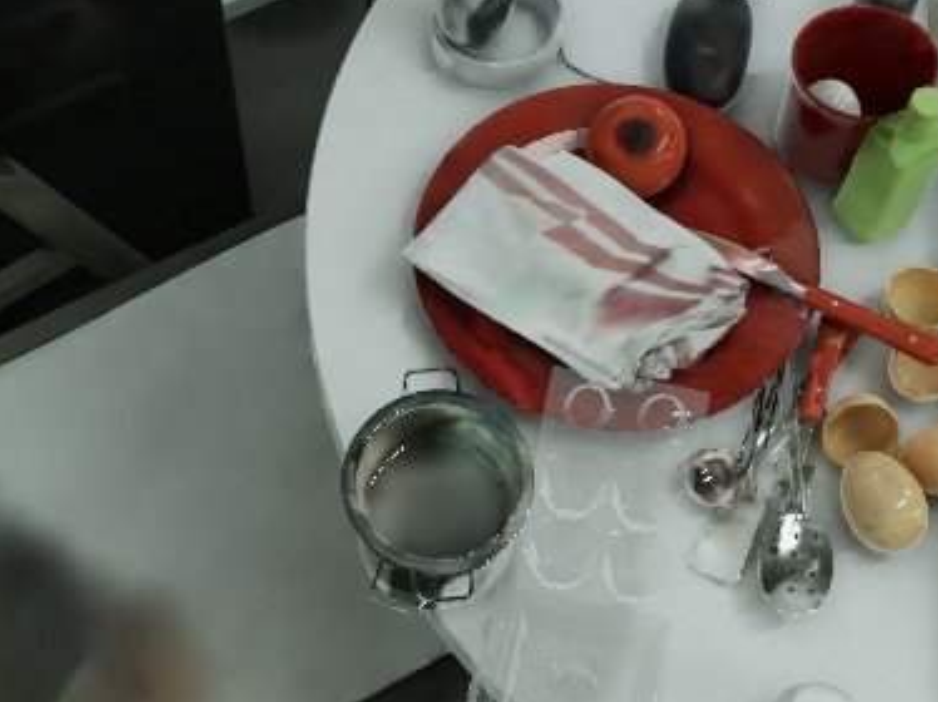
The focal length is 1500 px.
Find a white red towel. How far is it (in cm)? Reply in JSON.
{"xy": [593, 284], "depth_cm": 89.5}
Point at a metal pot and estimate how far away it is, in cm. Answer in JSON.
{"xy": [475, 490], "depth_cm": 85.9}
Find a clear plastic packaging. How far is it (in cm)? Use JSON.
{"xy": [573, 555], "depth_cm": 89.2}
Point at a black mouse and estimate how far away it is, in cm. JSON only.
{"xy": [723, 53], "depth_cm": 100.3}
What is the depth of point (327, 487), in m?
1.212
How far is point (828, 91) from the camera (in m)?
0.957
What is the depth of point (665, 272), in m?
0.884
